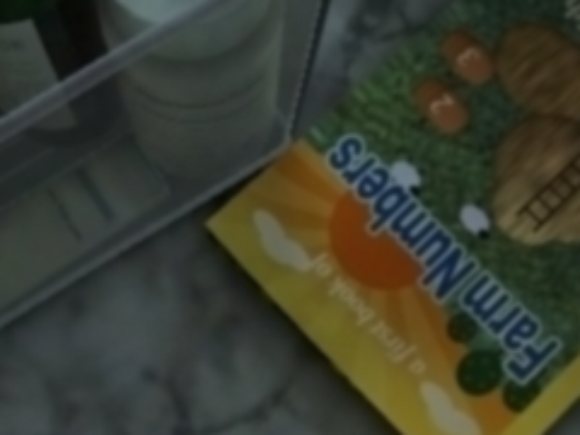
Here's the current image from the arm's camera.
Query: Guess how far the surface at (182, 332) is from the lens.
Result: About 11.4 in
Query: Say the depth of the surface at (102, 351).
Result: About 11.2 in
Query: Work out how far the yellow book at (508, 291) is from the camera's viewpoint.
Result: About 11.5 in
Query: I'd like to know the distance between the yellow book at (508, 291) and the surface at (189, 409).
Result: About 4.7 in
Query: Estimate how far the surface at (445, 165) lies from the surface at (390, 433) in the physical scene.
Result: About 3.8 in
Query: Does the surface at (561, 380) sit beyond the 30 in mark from the camera? Yes or no?
Result: No
